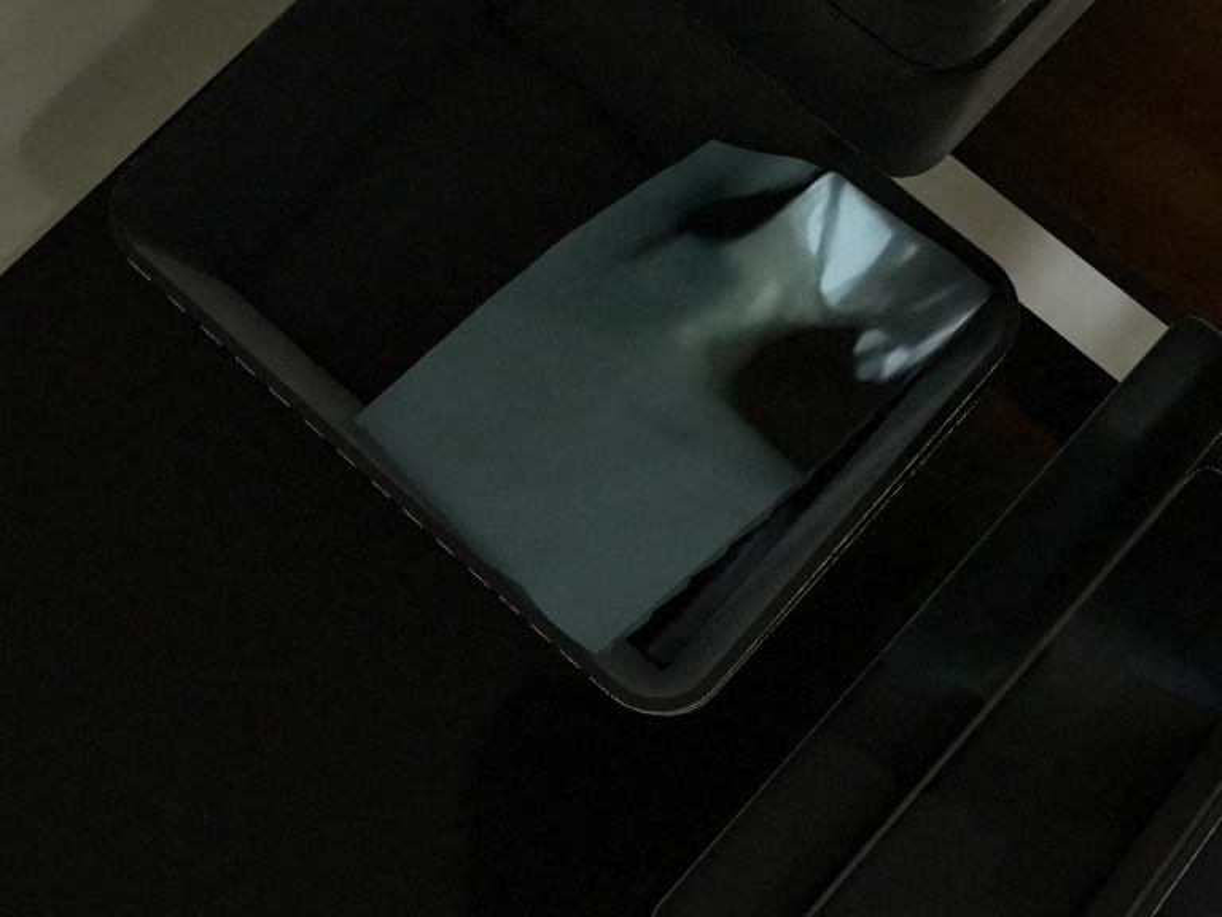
I want to know how far the packets is from the camera. Round it. Say it as you would aloud.
=> sixty-seven centimetres
Verify: width of the packets > 7 centimetres? (Y/N)
=> Y
wondering how long the packets is
Round it. Say it as you would aloud.
=> twenty-three centimetres
